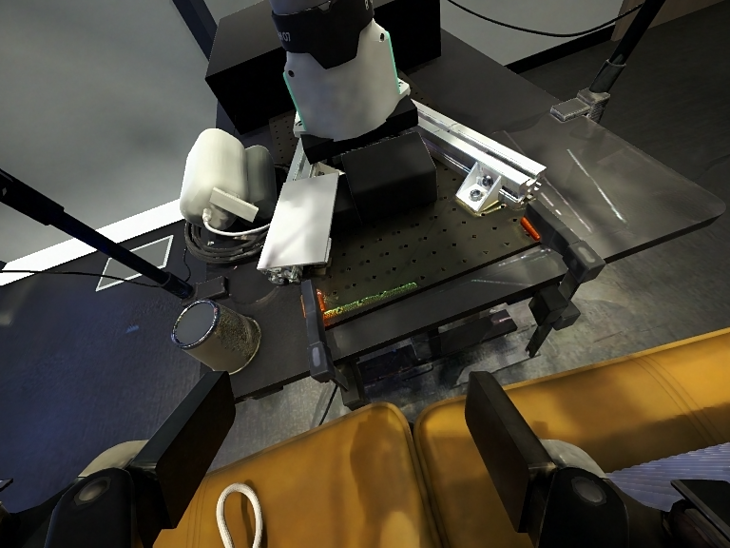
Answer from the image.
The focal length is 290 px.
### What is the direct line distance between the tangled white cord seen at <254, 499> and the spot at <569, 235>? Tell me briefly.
Estimated: 0.385 m.

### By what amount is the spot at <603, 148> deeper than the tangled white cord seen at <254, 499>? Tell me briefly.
by 0.105 m

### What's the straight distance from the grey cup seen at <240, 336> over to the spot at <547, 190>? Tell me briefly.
Roughly 0.404 m.

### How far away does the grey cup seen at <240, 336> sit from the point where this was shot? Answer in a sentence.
Its depth is about 0.316 m.

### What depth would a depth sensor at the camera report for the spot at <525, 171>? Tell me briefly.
About 0.333 m.

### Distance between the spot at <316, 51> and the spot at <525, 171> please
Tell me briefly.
Somewhere around 0.276 m.

